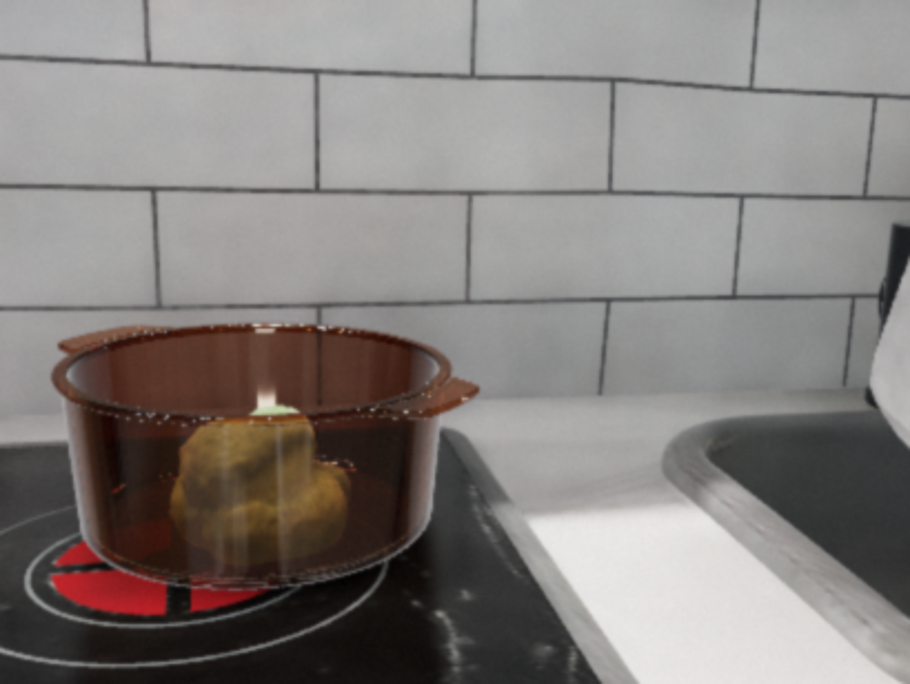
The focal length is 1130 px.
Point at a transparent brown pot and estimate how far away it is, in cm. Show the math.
Pixel: (158, 440)
Opposite edges: (69, 455), (437, 455)
Size in the image = 437 - 69 = 368 px
Real size ≈ 7.7 cm
Depth = focal length * real size / size in the image = 1130 * 7.7 / 368 = 23.6 cm
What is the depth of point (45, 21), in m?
0.33
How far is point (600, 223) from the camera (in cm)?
39.2
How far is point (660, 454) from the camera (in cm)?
34.6
